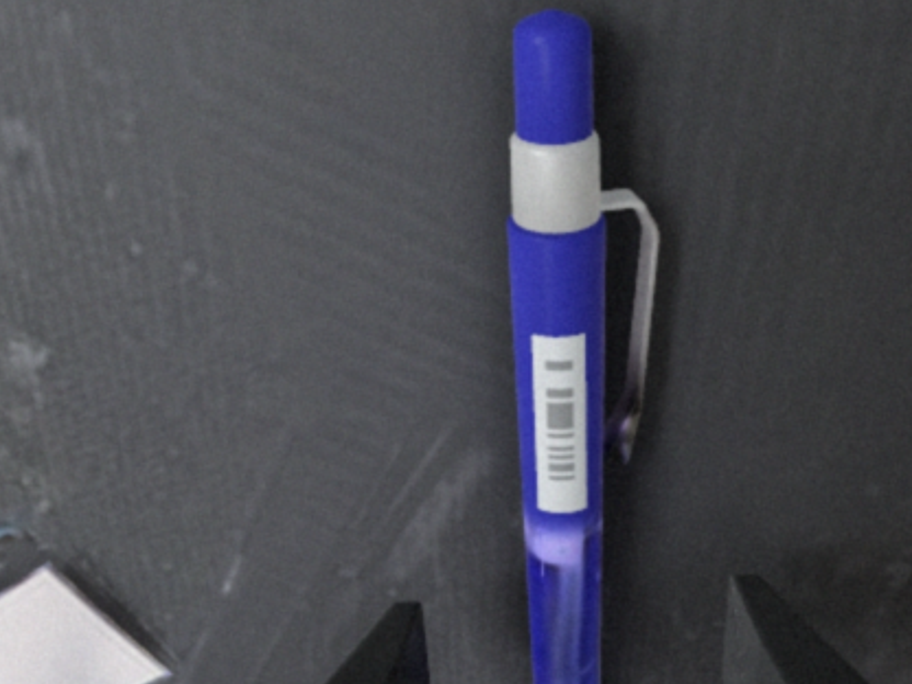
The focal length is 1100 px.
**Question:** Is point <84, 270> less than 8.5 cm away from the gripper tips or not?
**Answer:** Yes

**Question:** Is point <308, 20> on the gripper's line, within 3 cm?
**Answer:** No

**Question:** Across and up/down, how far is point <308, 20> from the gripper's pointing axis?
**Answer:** The gripper should go 2.3 cm left and 6.1 cm up.

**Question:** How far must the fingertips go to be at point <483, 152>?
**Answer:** Approximately 5.1 cm.

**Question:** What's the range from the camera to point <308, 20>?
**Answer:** 9.2 cm from the camera.

